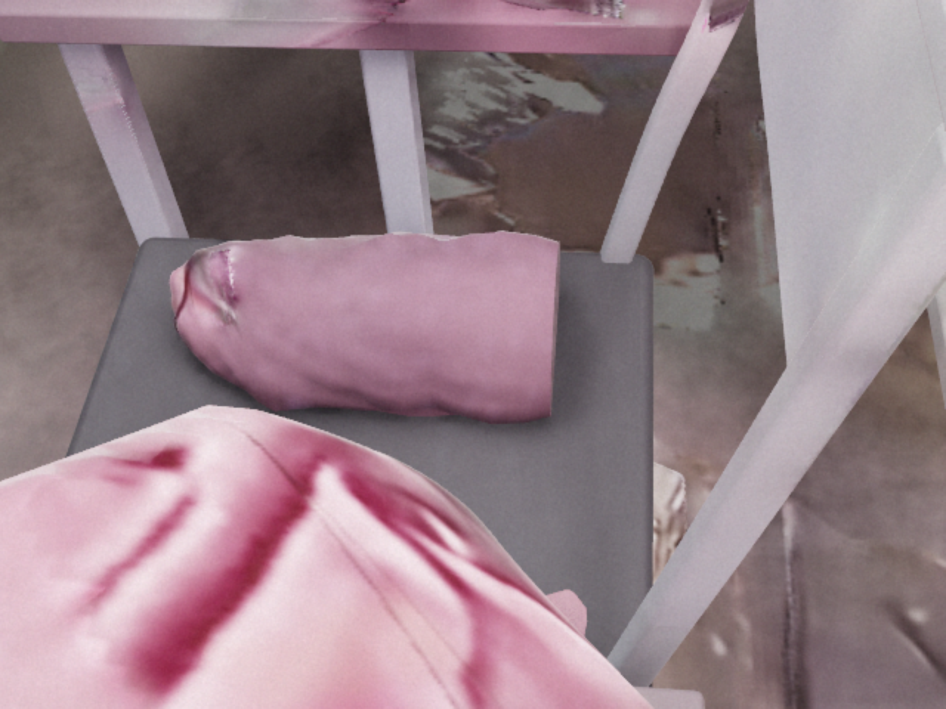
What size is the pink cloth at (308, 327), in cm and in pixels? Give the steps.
Physical span ≈ 24.9 cm
Edges: (174, 327), (557, 327)
Span in pixels = 557 − 174 = 383 px
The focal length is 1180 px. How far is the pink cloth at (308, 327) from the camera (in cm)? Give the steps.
Distance = focal length × physical span ÷ span in pixels = 1180 × 24.9 ÷ 383 = 76.7 cm
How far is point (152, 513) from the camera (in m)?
0.293
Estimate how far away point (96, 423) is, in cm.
77.8
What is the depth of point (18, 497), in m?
0.286
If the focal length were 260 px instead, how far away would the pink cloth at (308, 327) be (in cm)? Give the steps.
Distance = focal length × physical span ÷ span in pixels = 260 × 24.9 ÷ 383 = 16.9 cm
